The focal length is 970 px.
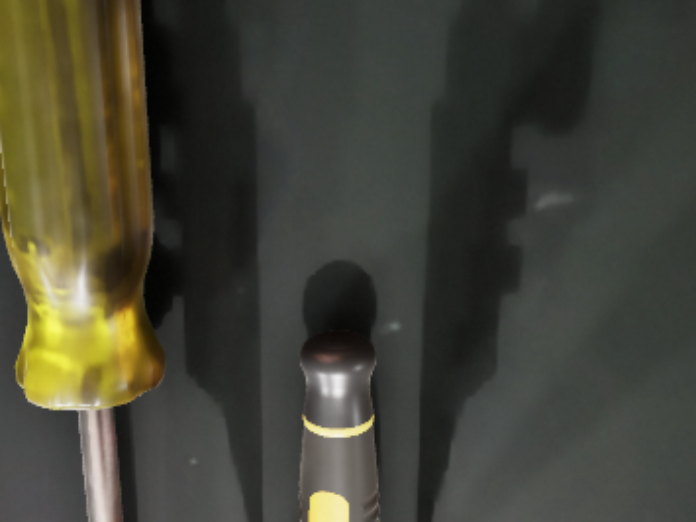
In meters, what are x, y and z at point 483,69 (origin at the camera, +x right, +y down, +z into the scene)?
(0.022, -0.030, 0.154)

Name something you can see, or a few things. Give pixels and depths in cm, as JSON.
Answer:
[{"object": "long yellow handled screwdriver", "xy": [89, 83], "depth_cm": 13.5}]

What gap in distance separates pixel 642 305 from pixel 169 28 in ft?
0.30

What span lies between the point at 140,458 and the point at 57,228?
0.05 meters

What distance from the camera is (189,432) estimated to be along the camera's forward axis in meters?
0.18

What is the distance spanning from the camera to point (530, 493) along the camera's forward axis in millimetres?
180

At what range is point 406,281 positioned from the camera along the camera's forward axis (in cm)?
16.6

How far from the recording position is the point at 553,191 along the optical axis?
0.527 ft

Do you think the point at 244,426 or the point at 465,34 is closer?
the point at 465,34

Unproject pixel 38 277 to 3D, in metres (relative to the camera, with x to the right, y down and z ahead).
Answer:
(-0.046, 0.002, 0.144)

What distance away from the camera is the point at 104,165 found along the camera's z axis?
5.50 inches

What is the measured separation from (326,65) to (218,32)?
0.058 ft

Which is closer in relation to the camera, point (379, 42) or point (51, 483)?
point (379, 42)

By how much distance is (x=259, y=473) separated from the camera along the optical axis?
17.8cm

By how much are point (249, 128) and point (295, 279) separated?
0.088 feet

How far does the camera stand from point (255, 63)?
154 millimetres

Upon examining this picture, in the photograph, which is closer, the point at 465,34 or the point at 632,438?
the point at 465,34

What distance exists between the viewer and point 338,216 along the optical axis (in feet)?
0.53
